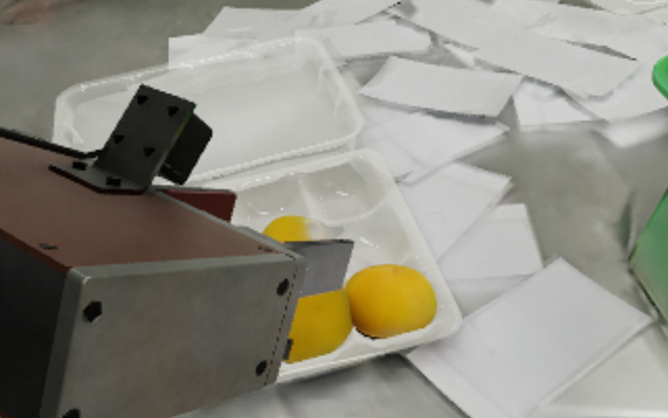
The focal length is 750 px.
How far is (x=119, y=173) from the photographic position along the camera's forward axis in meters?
0.26

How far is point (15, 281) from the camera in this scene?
173 mm

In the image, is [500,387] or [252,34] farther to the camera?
[252,34]

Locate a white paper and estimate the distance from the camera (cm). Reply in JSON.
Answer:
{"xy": [521, 7], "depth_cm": 67.8}

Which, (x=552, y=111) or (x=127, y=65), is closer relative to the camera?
(x=552, y=111)

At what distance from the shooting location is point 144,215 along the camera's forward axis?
225 mm

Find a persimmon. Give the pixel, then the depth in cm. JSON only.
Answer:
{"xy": [406, 294], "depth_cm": 37.4}

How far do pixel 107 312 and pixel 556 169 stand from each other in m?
0.40

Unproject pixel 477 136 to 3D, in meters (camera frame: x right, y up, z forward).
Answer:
(0.103, 0.052, 0.538)

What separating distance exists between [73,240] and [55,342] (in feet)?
0.09

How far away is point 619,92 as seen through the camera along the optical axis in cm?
55.5

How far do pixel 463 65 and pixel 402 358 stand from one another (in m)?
0.30

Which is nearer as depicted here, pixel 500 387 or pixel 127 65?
pixel 500 387

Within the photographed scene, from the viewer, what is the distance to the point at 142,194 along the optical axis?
25.0 cm

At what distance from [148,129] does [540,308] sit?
244 mm

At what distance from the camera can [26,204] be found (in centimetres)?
20.2

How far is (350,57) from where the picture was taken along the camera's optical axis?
0.65 metres

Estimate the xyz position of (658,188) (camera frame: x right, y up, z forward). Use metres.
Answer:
(0.209, 0.013, 0.478)

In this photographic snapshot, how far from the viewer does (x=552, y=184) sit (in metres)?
0.49
